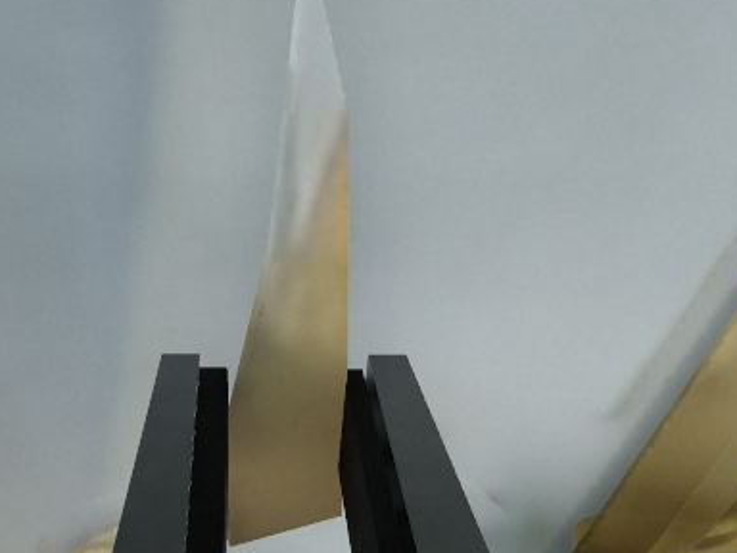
1. please estimate depth for the surface at (271, 239)
6.9 centimeters
2. What's the spatial distance between the surface at (285, 290) and the surface at (707, 417)?
8.7 centimeters
3. How far is the surface at (722, 431) from me, looking through this camera?
13.0 centimeters
4. What's the length of the vector from the surface at (425, 480) to the surface at (645, 546)?
9.2 centimeters
5. Depth estimate for the surface at (707, 417), please.
12.9 centimeters
6. Does the camera see the surface at (285, 290) from a shorter distance than the surface at (645, 546)?
Yes
7. Say the depth of the surface at (296, 459).
8.1 centimeters
